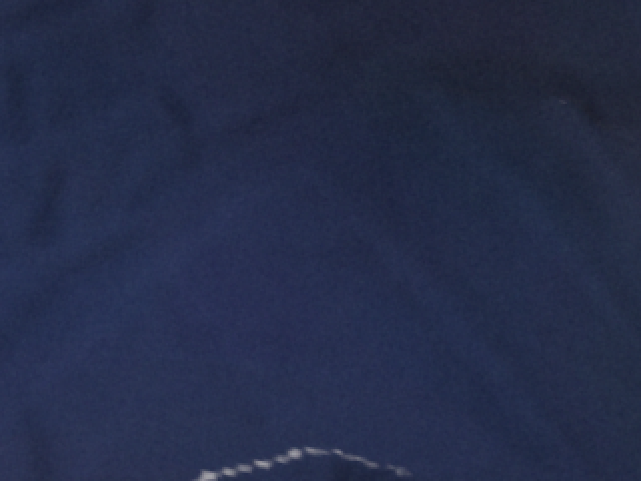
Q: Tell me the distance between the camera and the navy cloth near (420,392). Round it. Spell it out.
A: two hundred thirty-five centimetres
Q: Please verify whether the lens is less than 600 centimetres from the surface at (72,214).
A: yep
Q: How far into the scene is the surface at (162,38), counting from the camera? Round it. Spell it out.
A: two hundred forty-one centimetres
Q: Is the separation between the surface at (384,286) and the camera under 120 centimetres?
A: nope
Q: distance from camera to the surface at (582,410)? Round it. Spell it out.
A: two hundred thirty-five centimetres
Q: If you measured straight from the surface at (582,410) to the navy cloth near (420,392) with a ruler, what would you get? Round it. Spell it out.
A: six centimetres
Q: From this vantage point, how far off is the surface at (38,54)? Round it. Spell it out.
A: two hundred forty-one centimetres
